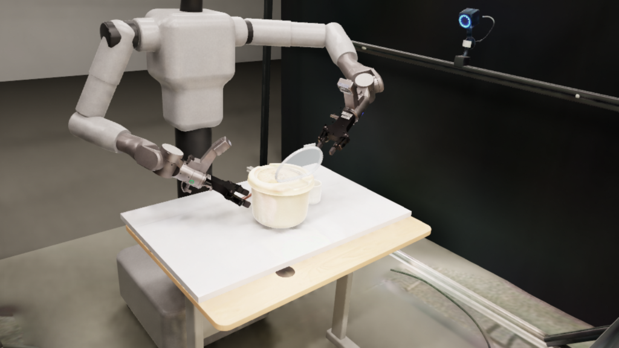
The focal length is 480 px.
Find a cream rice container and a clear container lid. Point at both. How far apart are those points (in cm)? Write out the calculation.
Cream rice container: at (264, 208), depth ≈ 143.2 cm
Clear container lid: at (302, 179), depth ≈ 144.9 cm
Gap in the image plane ≈ 14.1 cm
Depth gap = 144.9 − 143.2 = 1.7 cm
Total distance = √(gap in the image plane² + depth gap²) = √(14.1² + 1.7²) = 14.2 cm
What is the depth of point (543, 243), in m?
2.216
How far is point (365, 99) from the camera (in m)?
1.497
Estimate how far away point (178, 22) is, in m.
1.465
